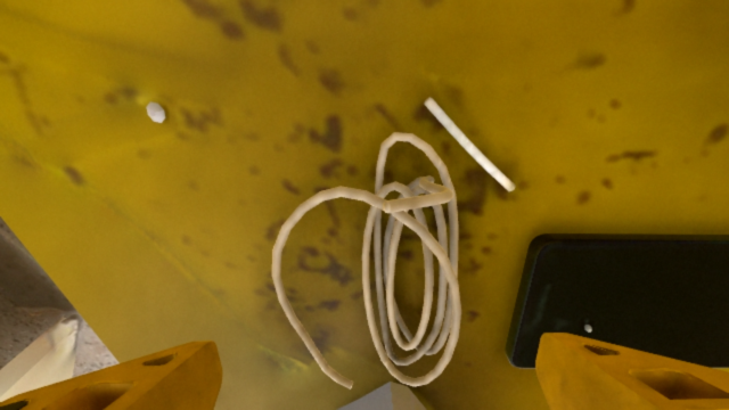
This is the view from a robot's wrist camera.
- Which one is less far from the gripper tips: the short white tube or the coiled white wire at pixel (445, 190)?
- The coiled white wire
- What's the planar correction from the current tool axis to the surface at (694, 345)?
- 5.8 inches right, 1.9 inches down
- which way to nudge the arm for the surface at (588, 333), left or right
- Right
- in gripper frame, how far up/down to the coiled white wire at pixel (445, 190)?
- 1.6 inches up
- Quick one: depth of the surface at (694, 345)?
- 6.1 inches
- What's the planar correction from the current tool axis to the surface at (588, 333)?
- 3.8 inches right, 1.5 inches down
